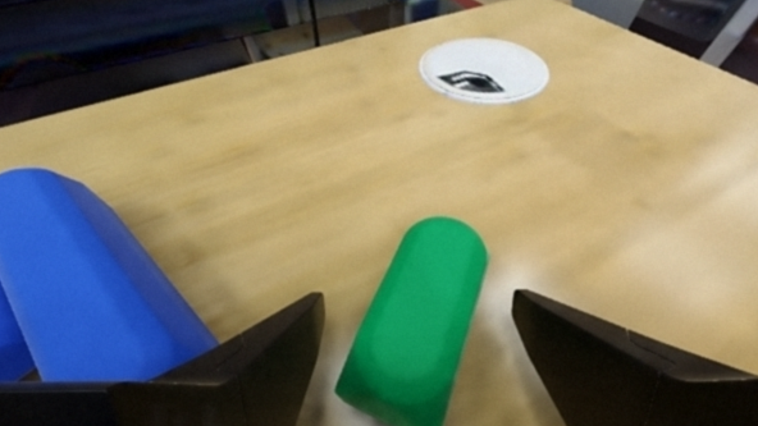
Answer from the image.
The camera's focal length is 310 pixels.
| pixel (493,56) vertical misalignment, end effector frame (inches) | 4.6 up |
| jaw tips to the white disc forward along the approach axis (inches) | 6.6 |
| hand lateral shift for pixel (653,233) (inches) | 4.4 right |
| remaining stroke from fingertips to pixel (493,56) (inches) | 6.6 |
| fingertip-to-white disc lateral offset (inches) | 2.8 right |
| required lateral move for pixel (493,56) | right |
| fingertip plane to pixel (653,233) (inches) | 1.6 |
